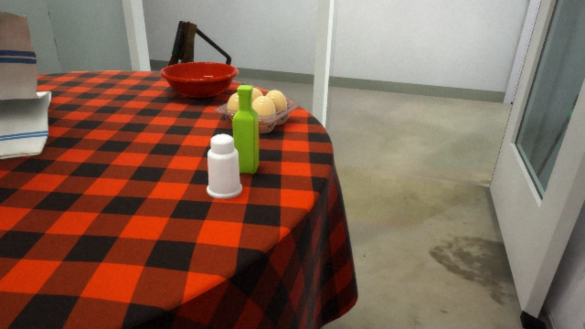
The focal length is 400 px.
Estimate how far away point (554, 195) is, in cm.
120.5
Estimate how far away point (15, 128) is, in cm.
66.0
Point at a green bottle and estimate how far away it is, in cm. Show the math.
Location: (250, 145)
Edges: (245, 85), (245, 173)
Apparent size = 173 - 85 = 88 px
Actual size ≈ 12.0 cm
Distance from the camera = focal length * actual size / apparent size = 400 * 12.0 / 88 = 54.5 cm
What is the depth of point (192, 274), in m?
0.369
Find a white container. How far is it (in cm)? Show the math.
Location: (227, 157)
Edges: (224, 134), (224, 198)
Apparent size = 198 - 134 = 64 px
Actual size ≈ 7.9 cm
Distance from the camera = focal length * actual size / apparent size = 400 * 7.9 / 64 = 49.4 cm
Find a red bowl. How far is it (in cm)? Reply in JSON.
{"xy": [194, 77], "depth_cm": 91.8}
